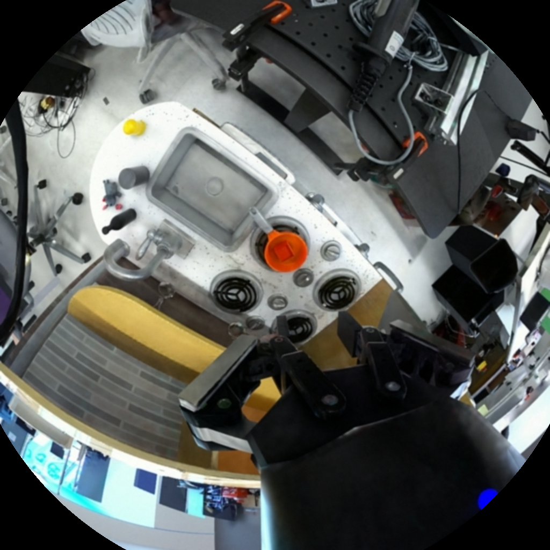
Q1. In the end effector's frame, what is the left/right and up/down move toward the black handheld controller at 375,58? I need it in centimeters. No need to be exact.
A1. Aligning the claw with the black handheld controller at 375,58 in the gripper's own frame takes 9 centimeters to the right and 30 centimeters up.

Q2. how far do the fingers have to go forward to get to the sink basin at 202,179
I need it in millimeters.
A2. Along the tool axis, the sink basin at 202,179 sits beyond the tool tip by 336 millimeters.

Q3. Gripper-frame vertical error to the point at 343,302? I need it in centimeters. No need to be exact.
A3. For the arm to point straight at the point at 343,302, its up/down shift in gripper coordinates is 11 centimeters down.

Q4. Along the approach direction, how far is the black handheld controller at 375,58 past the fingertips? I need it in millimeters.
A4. The gripper's remaining advance to be level with the black handheld controller at 375,58 is 32 millimeters.

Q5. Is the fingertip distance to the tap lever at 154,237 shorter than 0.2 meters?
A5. No.

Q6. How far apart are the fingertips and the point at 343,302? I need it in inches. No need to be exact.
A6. The separation between the fingertips and the point at 343,302 measures 17 inches.

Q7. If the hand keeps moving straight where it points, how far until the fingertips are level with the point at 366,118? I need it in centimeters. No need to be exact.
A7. The forward offset of the point at 366,118 from the gripper's fingertips along the gripper's pointing direction is 10 centimeters.

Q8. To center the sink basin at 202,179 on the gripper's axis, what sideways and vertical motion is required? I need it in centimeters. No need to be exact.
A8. The in-plane displacement from the gripper axis to the sink basin at 202,179 amounts to 19 centimeters to the left and 20 centimeters up.

